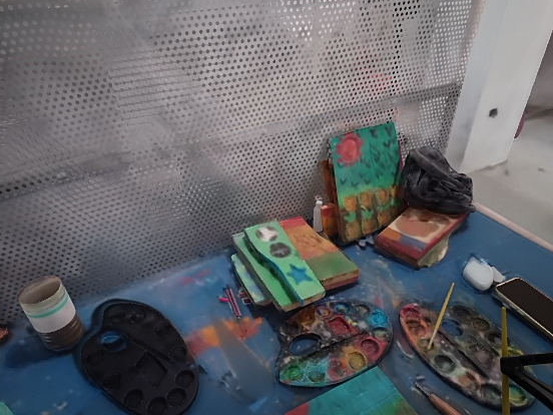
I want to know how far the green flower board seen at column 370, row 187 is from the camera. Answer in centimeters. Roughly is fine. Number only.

83

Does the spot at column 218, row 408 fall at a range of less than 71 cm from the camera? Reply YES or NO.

YES

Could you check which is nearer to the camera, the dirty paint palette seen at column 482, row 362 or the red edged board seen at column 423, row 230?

dirty paint palette

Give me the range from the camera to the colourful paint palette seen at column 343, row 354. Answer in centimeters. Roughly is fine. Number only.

59

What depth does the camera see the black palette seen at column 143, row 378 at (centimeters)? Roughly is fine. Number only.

56

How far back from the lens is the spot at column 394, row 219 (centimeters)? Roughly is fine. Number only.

87

